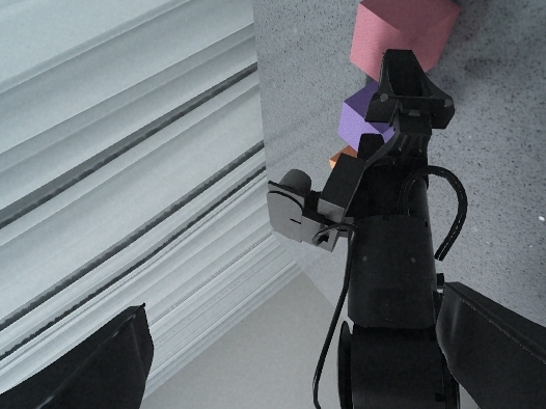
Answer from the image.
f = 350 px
State whether the spot at (352, 207) appears left or right of the gripper.
[A] left [B] right

[B] right

How much space is there between your fingertips and the spot at (515, 6)?
[A] 16.9 cm [B] 28.6 cm

[B] 28.6 cm

Measured only along the gripper's pointing direction, how far away from the fingertips is the spot at (352, 207)?
[A] 28.9 cm [B] 13.5 cm

[B] 13.5 cm

